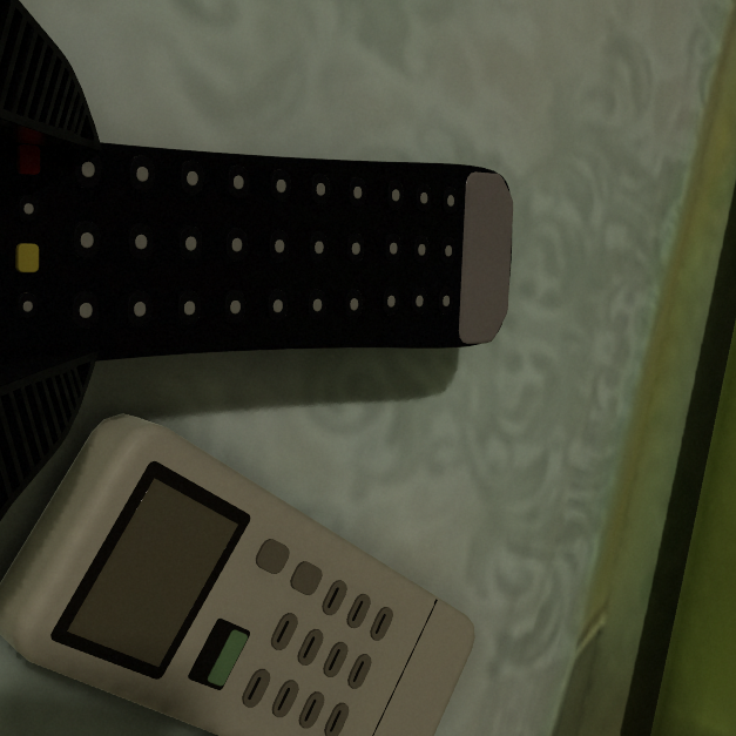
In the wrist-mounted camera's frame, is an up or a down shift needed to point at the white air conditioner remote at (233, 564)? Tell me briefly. Down, in its own frame.
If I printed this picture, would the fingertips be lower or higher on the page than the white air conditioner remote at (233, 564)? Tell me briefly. In the picture, the fingertips appear higher than the white air conditioner remote at (233, 564).
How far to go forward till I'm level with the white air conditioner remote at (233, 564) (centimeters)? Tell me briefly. 4.2 centimeters in the pointing direction.
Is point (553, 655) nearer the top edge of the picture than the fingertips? No.
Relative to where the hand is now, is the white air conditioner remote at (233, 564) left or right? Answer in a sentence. Pretty sure it's right.
